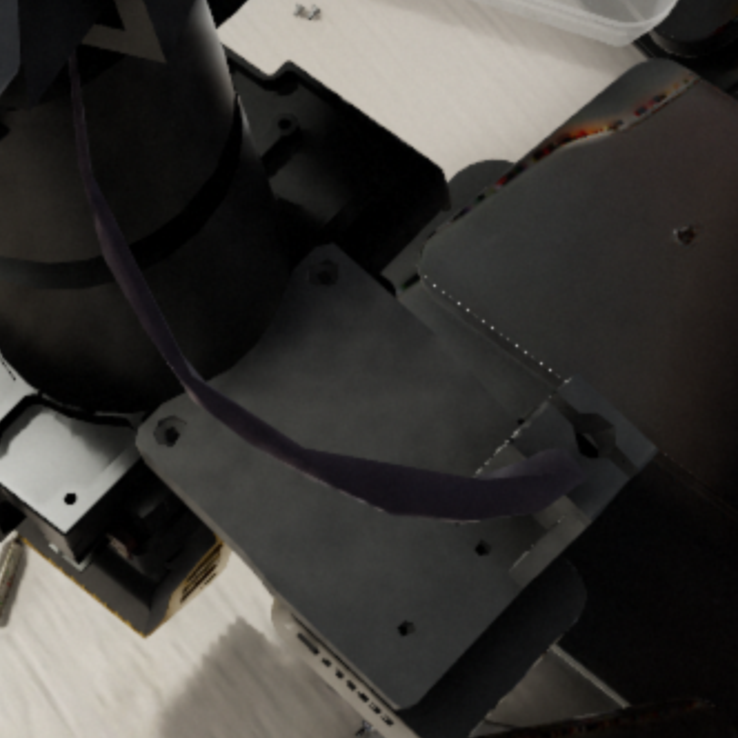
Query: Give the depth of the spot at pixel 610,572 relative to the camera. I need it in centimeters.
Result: 83.7 cm, roughly.
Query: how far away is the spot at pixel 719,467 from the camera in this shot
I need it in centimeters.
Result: Its depth is about 83.6 cm.
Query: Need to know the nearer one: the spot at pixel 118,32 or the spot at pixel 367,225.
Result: That would be the spot at pixel 118,32.
